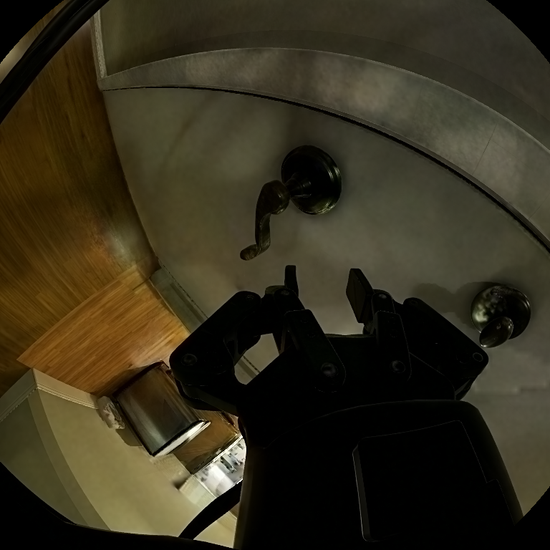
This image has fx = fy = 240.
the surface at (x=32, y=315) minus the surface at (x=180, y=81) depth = 0.513 m.
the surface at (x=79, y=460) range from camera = 0.683 m.
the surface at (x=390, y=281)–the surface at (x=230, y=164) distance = 0.231 m.
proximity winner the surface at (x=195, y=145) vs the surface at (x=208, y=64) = The surface at (x=208, y=64).
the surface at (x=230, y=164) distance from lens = 0.278 m.
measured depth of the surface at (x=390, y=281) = 0.204 m.
